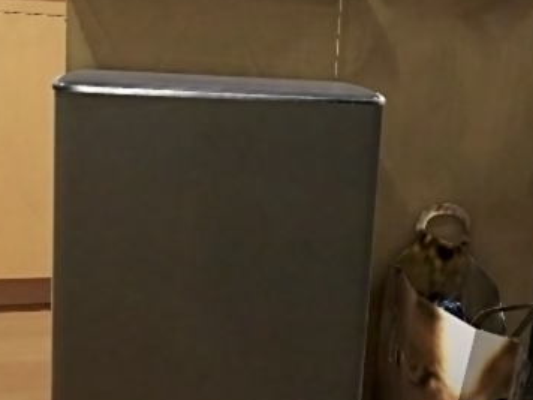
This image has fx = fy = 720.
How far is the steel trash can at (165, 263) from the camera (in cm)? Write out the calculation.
True size ≈ 45.2 cm
Opposite edges: (52, 263), (371, 265)
Size in the image = √((371 - 52)² + (265 - 263)²) = 319 px
Depth = focal length · true size / size in the image = 720 · 45.2 / 319 = 102.0 cm
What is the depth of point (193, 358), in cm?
105.1
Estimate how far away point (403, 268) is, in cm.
139.5
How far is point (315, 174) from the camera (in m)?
1.046
